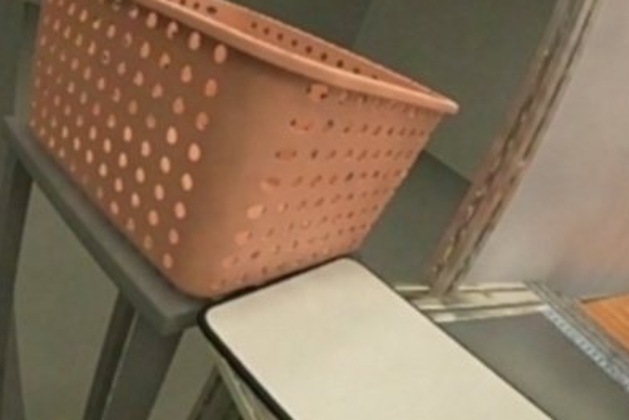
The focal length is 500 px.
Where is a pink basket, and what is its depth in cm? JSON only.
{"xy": [248, 195], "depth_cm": 28.2}
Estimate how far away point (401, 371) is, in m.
0.314
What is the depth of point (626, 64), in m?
0.485
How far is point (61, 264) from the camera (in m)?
1.459
